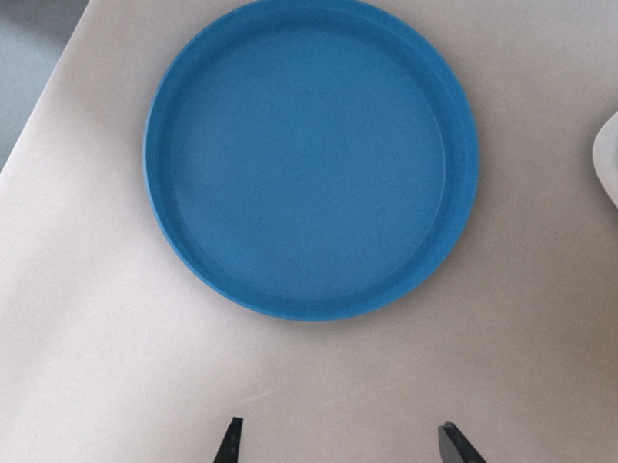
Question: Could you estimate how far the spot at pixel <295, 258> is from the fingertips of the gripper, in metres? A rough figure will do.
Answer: 0.07 metres.

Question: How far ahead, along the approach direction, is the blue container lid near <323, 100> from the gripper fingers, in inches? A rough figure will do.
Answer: 4 inches.

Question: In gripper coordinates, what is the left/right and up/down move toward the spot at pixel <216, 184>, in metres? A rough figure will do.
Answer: 0.04 metres to the left; 0.04 metres up.

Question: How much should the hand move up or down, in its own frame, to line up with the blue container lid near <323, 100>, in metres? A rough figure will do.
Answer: 0.07 metres up.

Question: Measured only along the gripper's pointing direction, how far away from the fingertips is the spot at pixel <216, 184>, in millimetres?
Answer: 84 millimetres.

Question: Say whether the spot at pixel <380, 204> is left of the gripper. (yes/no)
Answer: No.

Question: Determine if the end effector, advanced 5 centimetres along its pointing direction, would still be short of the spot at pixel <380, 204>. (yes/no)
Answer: Yes.

